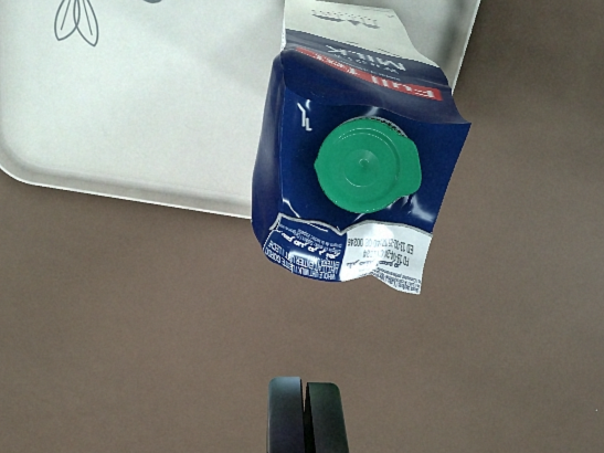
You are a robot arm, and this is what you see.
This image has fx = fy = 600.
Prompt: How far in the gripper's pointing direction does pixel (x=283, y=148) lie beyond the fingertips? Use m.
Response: 0.110

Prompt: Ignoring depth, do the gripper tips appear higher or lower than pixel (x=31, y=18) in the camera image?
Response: Lower.

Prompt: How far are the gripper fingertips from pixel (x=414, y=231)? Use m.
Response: 0.111

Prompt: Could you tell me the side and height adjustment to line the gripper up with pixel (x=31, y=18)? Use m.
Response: left by 0.161; up by 0.046

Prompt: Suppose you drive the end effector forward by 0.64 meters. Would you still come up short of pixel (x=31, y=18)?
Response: No.

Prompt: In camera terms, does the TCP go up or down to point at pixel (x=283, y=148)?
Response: up

